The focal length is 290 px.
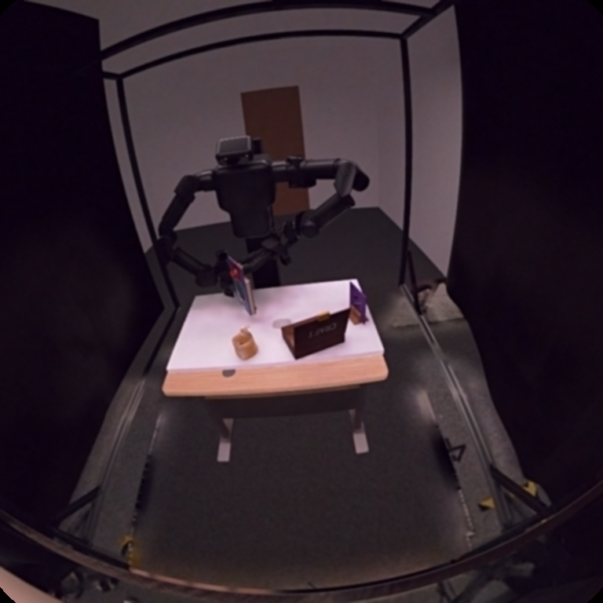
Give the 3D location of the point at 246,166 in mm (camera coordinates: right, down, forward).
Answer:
(-226, -549, 1065)

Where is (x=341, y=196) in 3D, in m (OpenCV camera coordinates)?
(0.137, -0.356, 0.922)

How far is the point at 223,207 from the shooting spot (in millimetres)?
1170

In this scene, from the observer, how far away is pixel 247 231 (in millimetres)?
1266

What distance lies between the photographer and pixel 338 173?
93.2 cm

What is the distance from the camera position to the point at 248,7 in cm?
78.9

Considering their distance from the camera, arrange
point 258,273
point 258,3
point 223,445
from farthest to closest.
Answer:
point 258,273, point 223,445, point 258,3

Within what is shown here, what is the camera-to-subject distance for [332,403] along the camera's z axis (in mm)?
1183

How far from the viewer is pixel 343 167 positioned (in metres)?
0.92

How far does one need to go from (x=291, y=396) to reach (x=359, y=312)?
1.453 feet

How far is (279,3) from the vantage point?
0.79 m

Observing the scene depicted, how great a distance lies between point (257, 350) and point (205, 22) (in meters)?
1.53

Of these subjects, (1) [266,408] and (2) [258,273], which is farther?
(2) [258,273]

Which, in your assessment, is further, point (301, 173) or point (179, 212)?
point (179, 212)

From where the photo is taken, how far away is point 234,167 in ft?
3.50

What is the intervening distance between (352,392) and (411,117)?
182.8 centimetres

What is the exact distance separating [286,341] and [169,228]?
76.0 cm
